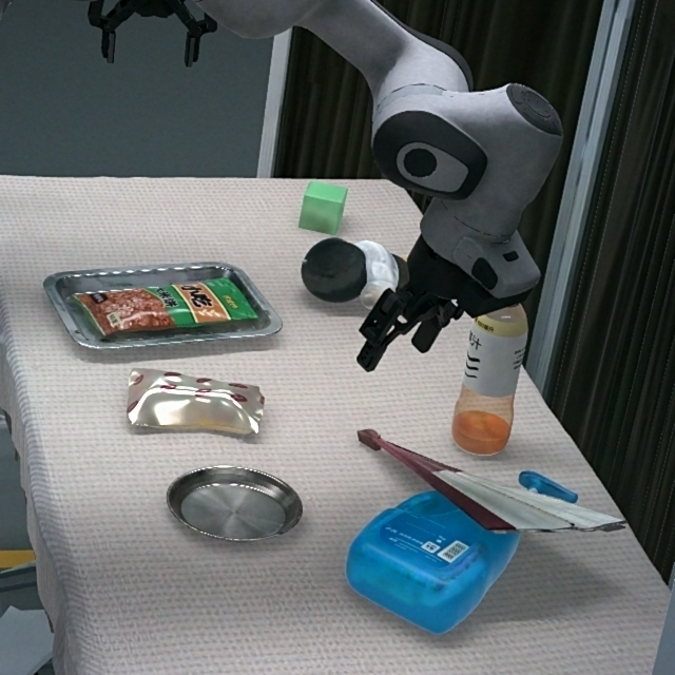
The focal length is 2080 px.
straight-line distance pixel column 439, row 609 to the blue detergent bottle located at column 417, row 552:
0.07 m
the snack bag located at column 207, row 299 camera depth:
2.54 m
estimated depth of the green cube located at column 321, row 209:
2.80 m
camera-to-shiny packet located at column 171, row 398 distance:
2.32 m
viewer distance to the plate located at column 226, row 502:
2.20 m
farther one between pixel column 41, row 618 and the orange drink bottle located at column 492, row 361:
pixel column 41, row 618
